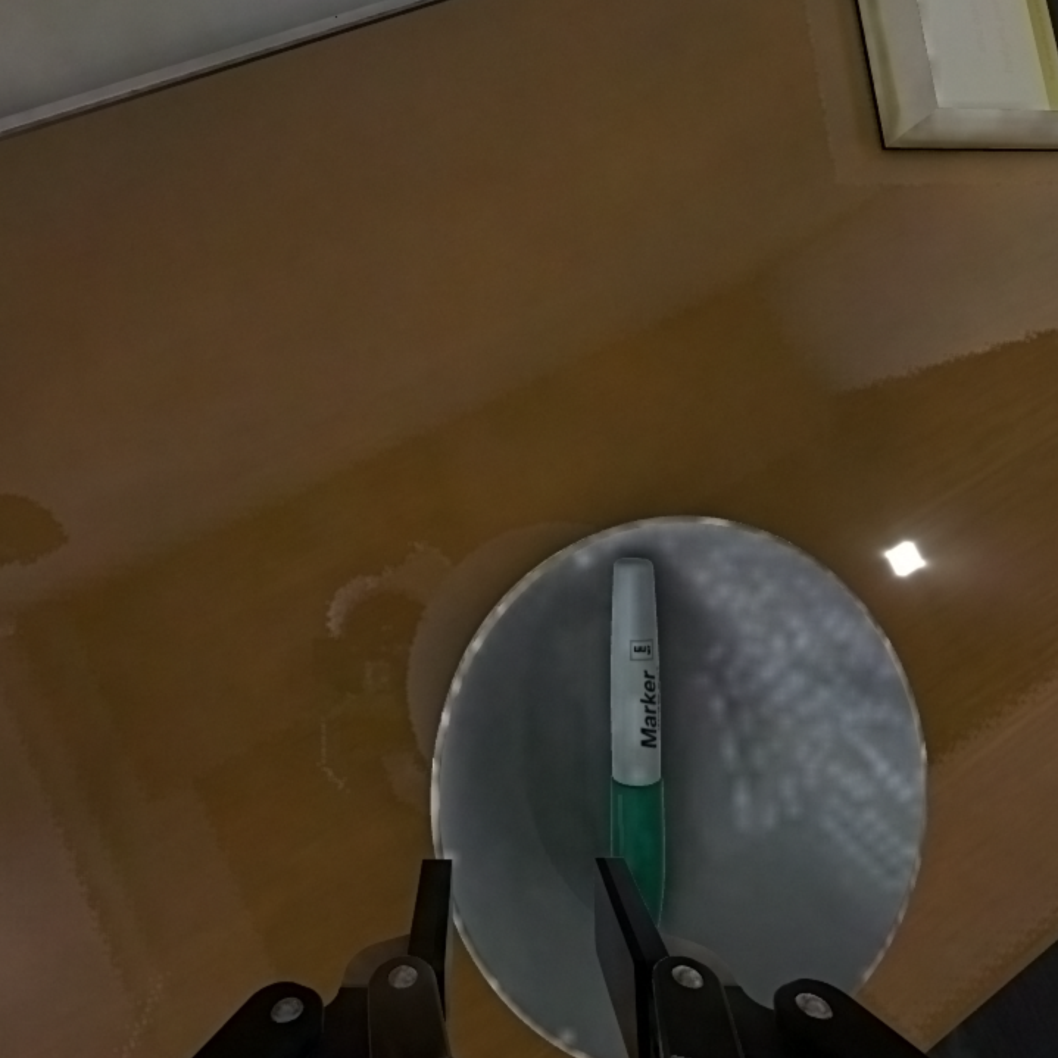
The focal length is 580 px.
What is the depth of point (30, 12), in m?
0.220
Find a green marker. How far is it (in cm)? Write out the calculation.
Position in the image: (645, 729)
Endpoints: (635, 558), (635, 785)
Span in the image = 785 - 558 = 227 px
Actual span: about 8.6 cm
Depth = focal length * actual span / span in the image = 580 * 8.6 / 227 = 22.0 cm
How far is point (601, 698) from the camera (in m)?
0.258
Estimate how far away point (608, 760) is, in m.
0.255
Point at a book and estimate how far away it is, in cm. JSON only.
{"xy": [989, 13], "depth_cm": 30.3}
